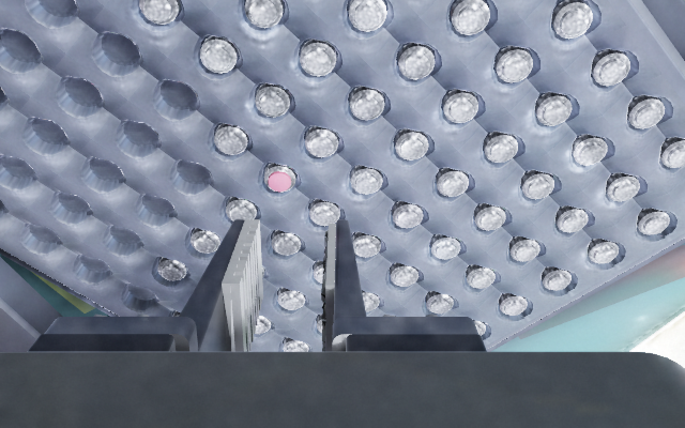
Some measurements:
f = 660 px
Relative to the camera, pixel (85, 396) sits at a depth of 93 mm.
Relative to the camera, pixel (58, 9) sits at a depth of 171 mm.
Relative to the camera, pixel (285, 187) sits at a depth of 201 mm.
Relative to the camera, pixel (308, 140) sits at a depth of 192 mm.
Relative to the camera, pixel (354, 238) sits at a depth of 218 mm.
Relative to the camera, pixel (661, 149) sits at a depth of 197 mm.
